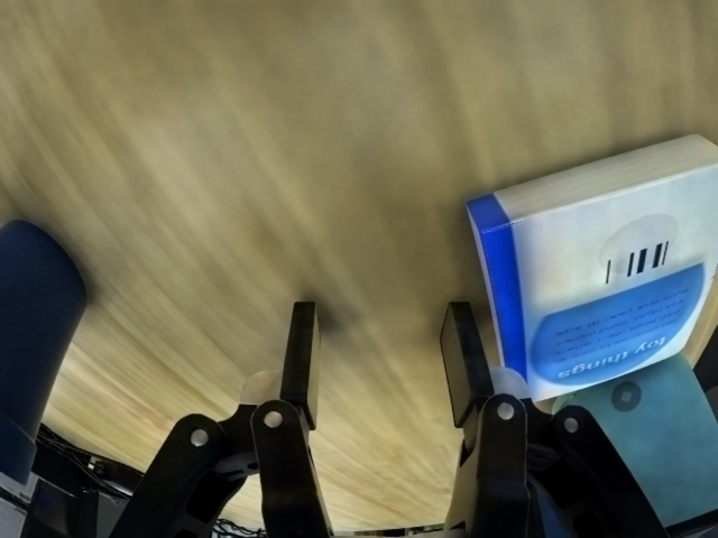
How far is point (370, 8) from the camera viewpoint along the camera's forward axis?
60 mm

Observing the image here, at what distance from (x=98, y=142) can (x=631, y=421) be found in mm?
222

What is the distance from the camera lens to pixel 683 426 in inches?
3.62

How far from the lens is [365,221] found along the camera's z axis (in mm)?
95

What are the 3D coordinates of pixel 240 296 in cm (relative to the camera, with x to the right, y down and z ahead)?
(-4.1, 0.9, 11.5)

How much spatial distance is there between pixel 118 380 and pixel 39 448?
0.29 meters

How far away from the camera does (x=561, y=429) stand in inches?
2.79

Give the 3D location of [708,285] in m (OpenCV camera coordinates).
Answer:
(0.129, 0.006, 0.083)

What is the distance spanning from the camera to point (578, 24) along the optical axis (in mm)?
57

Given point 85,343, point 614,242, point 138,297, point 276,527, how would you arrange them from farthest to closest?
point 85,343, point 138,297, point 614,242, point 276,527

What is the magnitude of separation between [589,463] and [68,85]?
16.9 cm

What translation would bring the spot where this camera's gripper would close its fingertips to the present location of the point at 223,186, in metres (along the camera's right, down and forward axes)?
(-0.045, -0.038, -0.032)

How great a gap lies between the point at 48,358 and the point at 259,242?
0.09 meters

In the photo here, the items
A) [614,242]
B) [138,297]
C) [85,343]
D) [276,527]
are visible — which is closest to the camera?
[276,527]

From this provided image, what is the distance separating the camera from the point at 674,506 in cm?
7.3

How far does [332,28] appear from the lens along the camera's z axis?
6.3 cm

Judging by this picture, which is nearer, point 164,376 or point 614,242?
point 614,242

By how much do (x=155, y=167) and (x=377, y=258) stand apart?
70 mm

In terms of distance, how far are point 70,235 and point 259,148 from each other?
0.280 ft

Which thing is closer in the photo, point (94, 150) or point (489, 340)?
point (94, 150)

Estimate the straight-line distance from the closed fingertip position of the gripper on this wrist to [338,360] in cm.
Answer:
3.1

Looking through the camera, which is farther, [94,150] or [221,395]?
[221,395]

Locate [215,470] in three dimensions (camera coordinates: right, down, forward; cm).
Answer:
(-3.7, 5.2, 7.5)

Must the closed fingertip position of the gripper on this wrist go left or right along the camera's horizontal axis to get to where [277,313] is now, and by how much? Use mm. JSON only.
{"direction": "left", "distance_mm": 37}

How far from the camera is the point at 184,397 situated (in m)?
0.17

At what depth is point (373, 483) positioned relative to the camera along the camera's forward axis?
0.26 metres

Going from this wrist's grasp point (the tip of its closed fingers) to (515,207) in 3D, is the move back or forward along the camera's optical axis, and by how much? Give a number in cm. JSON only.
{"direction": "back", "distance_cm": 4.1}
